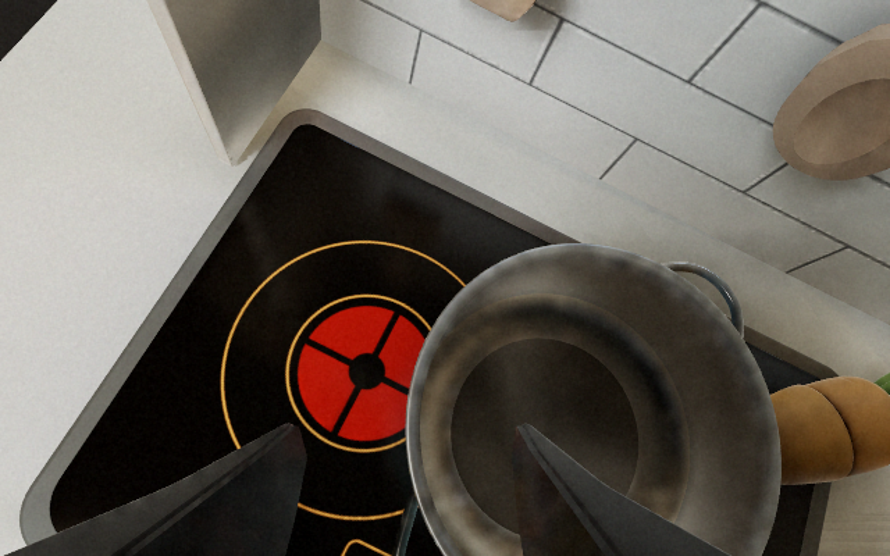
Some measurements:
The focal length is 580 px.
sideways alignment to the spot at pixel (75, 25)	15cm to the left
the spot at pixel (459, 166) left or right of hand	right
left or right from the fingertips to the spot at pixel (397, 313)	left
